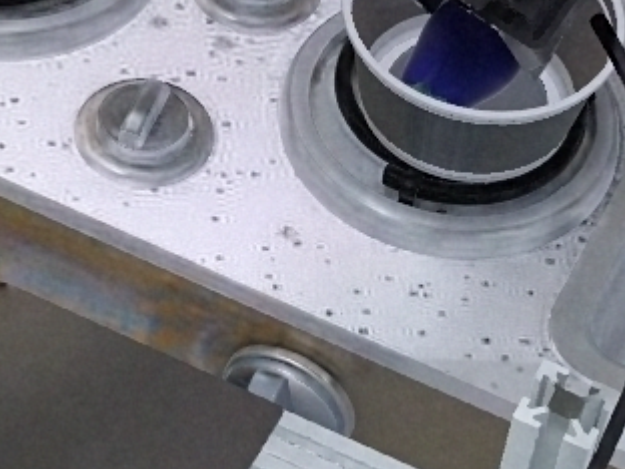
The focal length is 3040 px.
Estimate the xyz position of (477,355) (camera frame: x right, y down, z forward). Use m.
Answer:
(0.061, 0.045, 1.132)

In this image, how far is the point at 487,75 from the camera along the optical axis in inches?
45.42

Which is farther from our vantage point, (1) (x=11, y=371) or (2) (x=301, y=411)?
(2) (x=301, y=411)

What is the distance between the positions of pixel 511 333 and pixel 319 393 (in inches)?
3.09

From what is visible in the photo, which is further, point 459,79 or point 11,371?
point 459,79

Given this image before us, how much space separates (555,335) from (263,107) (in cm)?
15.4

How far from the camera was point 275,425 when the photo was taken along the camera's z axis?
1023 millimetres

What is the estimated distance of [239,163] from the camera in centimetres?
118.1

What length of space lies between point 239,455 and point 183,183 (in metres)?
0.186

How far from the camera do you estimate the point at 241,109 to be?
1.199 metres

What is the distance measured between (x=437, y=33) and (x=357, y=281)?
9.9 cm

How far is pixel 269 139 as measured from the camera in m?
1.190

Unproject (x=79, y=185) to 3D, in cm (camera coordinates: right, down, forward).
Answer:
(-9.0, -1.9, 116.5)

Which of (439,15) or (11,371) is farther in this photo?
(439,15)

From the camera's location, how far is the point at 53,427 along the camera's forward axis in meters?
1.012

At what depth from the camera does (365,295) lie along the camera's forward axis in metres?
1.145

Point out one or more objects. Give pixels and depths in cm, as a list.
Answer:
- stove knob [127, 125]: 116.2 cm

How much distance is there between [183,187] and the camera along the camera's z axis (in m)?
1.170
